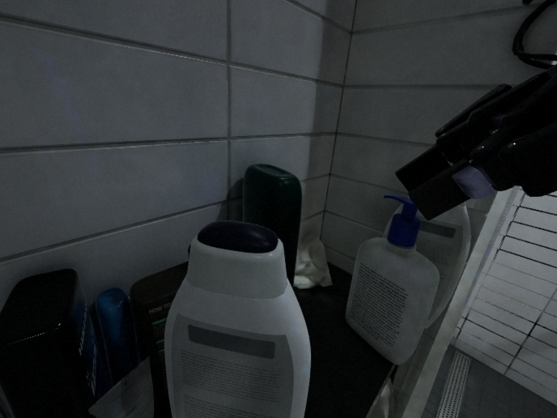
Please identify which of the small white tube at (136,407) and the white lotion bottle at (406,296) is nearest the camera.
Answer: The small white tube
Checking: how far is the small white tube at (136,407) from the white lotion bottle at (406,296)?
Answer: Approx. 27.9 cm
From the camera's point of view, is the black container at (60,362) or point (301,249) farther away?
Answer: Point (301,249)
